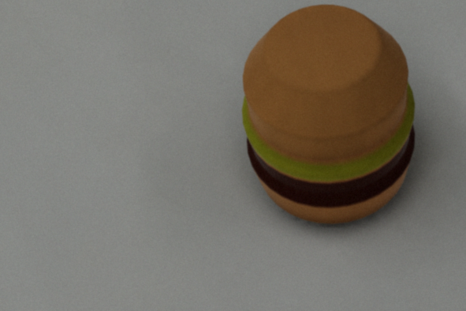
- will need to grip the toy burger, how wide is it
(Unit: inches) A rough figure will do. Digits only.
= 2
- What's the camera depth reading for the toy burger, in inches? A rough figure will do. Digits only.
= 15
